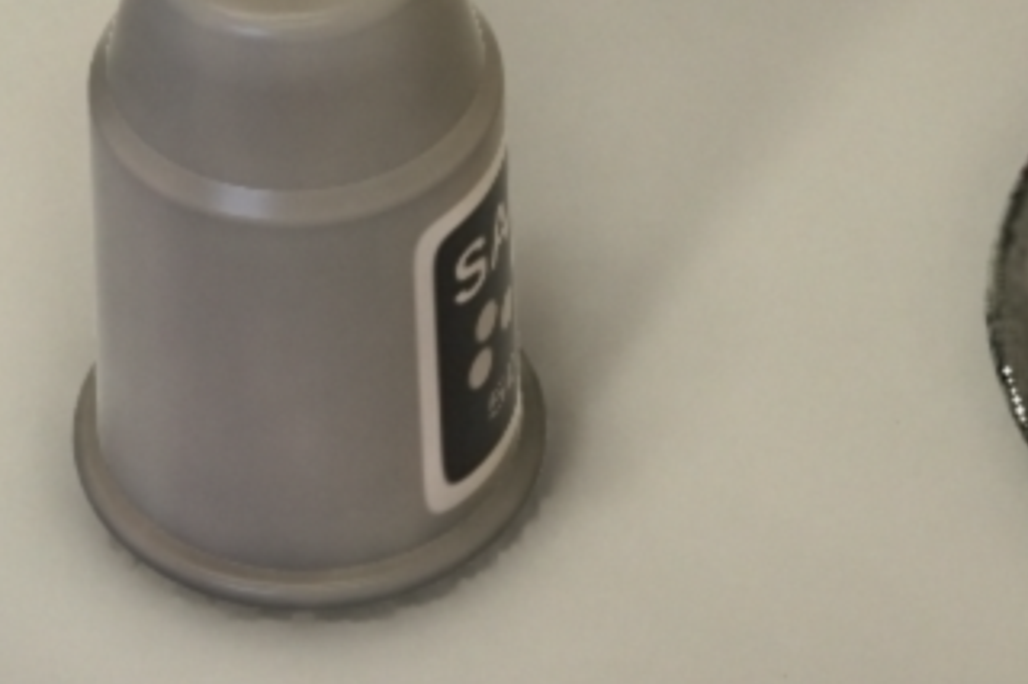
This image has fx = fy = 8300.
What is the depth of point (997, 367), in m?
0.817
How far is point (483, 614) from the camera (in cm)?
80.2
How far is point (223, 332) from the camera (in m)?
0.780
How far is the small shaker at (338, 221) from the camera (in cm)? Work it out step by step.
Physical span ~ 4.0 cm
Edge pixels: (89, 221), (510, 221)
Span in pixels = 510 - 89 = 421 px
Distance = focal length * physical span / span in pixels = 8300 * 4.0 / 421 = 78.9 cm
